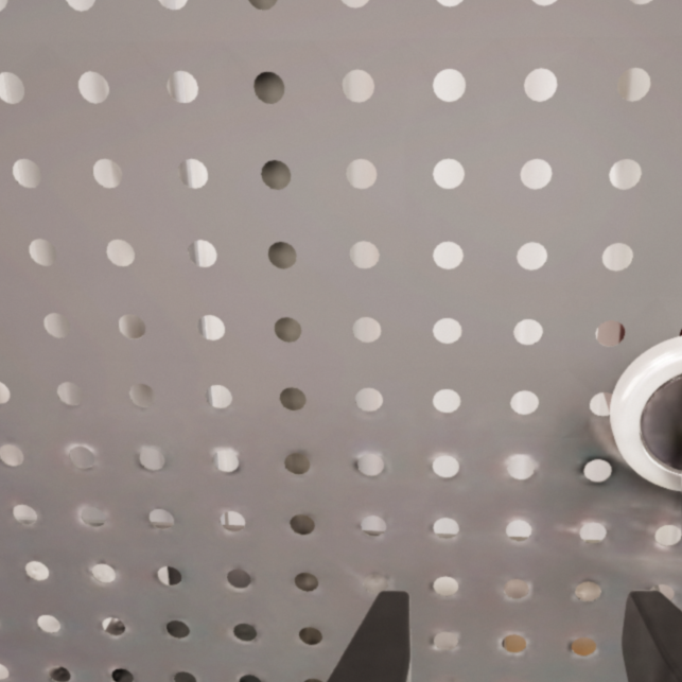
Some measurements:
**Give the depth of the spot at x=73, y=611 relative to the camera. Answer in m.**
0.21 m.

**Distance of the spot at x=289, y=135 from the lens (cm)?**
15 cm.

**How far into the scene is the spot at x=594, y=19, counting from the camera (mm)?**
136 mm.

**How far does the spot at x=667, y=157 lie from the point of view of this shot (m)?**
0.14 m.

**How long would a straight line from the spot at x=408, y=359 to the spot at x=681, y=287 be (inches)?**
2 in.

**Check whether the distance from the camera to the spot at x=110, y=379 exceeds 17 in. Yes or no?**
No.

